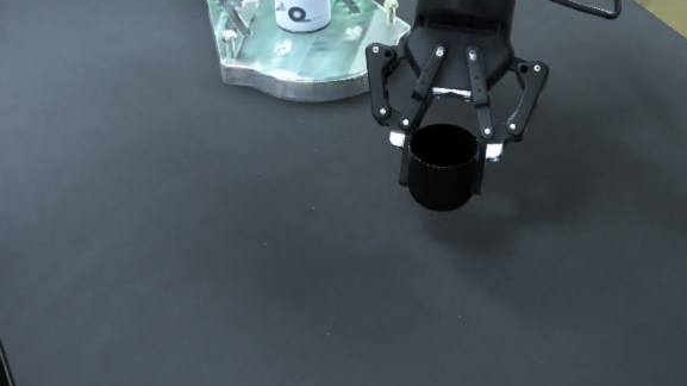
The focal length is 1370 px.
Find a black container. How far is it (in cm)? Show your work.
Position in the image: (447, 150)
Endpoints: (444, 124), (444, 212)
Span in the image = 212 − 124 = 88 px
True span ≈ 6.7 cm
Distance = focal length × true span ÷ span in the image = 1370 × 6.7 ÷ 88 = 104.3 cm
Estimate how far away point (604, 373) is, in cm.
92.2
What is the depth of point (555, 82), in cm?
124.9
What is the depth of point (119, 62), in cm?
129.8
